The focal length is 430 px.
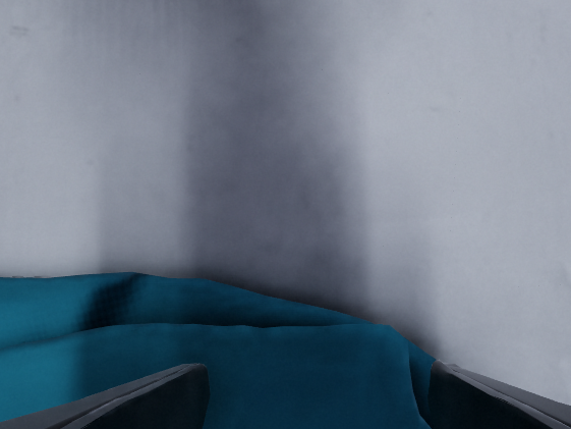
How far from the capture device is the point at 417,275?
0.14 meters

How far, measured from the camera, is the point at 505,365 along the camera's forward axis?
13.4 cm

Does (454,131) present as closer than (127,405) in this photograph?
No

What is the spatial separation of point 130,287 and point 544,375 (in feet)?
0.44

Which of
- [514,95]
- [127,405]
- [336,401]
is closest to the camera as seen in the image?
[127,405]

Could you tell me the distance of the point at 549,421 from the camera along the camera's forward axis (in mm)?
52

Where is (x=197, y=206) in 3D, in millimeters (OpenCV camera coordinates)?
(-30, -3, 149)

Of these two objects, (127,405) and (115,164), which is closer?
(127,405)

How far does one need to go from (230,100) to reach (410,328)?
9.9cm

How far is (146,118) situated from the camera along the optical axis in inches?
6.09

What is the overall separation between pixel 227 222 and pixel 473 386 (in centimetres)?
9.5

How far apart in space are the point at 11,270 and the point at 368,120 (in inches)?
5.19

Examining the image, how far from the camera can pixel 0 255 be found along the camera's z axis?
154 mm

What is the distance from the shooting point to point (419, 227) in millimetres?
141

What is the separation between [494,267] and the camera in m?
0.14

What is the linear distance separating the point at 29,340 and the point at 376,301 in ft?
0.36

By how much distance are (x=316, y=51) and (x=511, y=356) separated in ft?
0.40

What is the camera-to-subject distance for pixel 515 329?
134 millimetres

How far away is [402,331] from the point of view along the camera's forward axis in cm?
13.8

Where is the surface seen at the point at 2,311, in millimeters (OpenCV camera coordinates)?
(-89, 30, 145)

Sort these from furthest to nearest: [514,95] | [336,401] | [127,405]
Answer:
[514,95]
[336,401]
[127,405]

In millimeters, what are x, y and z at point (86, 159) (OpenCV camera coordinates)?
(-69, -19, 155)

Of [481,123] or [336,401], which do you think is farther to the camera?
[481,123]
